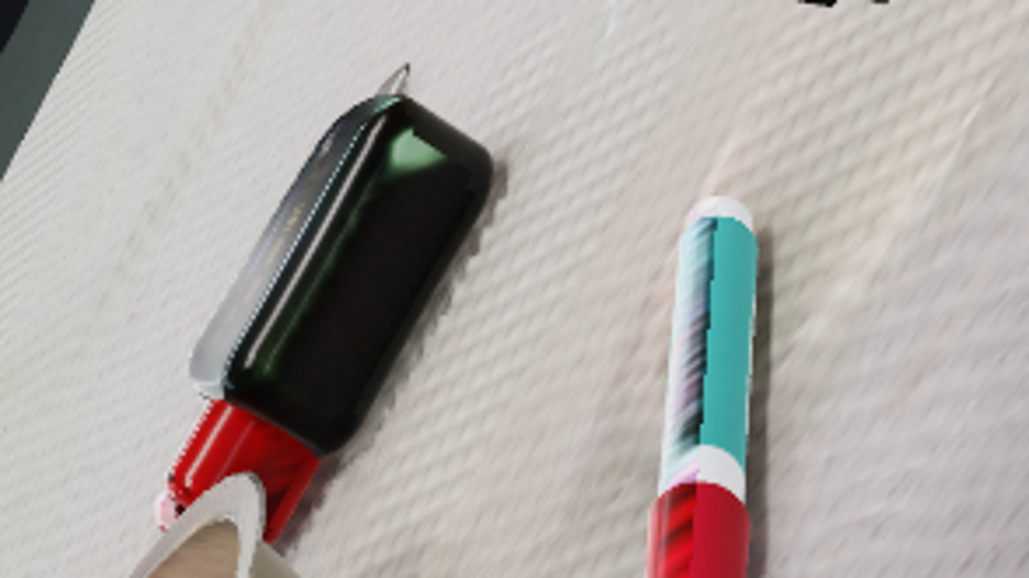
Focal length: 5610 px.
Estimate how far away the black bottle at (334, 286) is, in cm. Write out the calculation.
True span ≈ 7.7 cm
Endpoints: (261, 416), (434, 112)
Span in pixels = √((434 − 261)² + (416 − 112)²) = 350 px
Depth = focal length × true span / span in pixels = 5610 × 7.7 / 350 = 123.4 cm
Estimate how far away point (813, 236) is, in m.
1.01
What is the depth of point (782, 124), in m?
1.07
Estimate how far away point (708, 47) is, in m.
1.15
